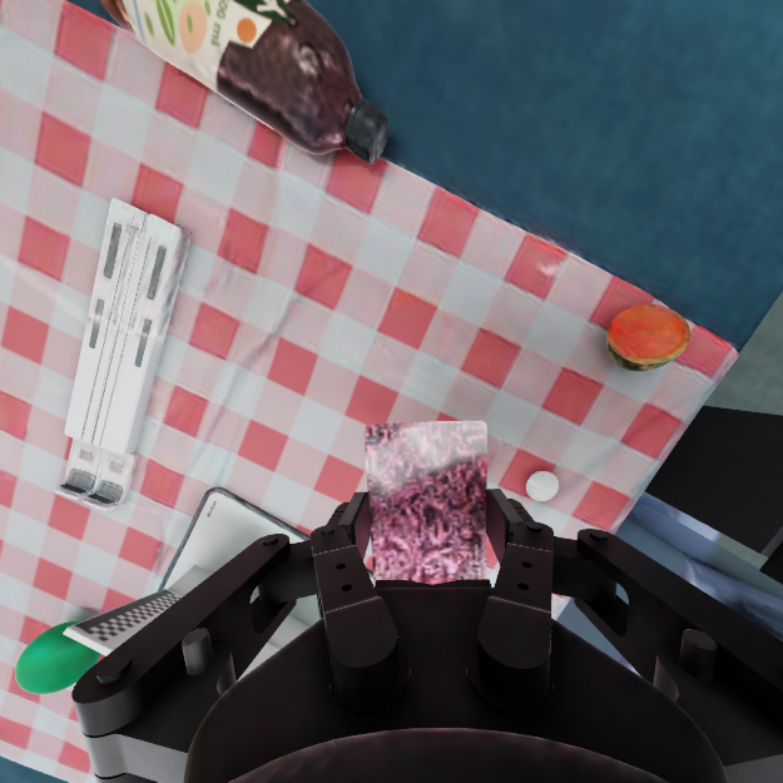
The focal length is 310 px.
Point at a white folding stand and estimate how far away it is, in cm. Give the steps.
Location: (128, 330)
Endpoints: (92, 505), (152, 214)
Apparent span = √((152 − 92)² + (505 − 214)²) = 297 px
Physical span ≈ 27.9 cm
Depth = focal length × physical span / apparent span = 310 × 27.9 / 297 = 29.1 cm
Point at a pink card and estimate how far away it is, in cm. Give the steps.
Location: (415, 476)
Endpoints: (369, 503), (485, 501)
Apparent span = √((485 − 369)² + (503 − 501)²) = 116 px
Physical span ≈ 5.6 cm
Depth = focal length × physical span / apparent span = 310 × 5.6 / 116 = 15.0 cm
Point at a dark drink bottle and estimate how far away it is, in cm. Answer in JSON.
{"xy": [244, 59], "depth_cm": 19.3}
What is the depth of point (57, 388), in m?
0.30
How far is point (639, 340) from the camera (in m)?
0.24
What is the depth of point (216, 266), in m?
0.28
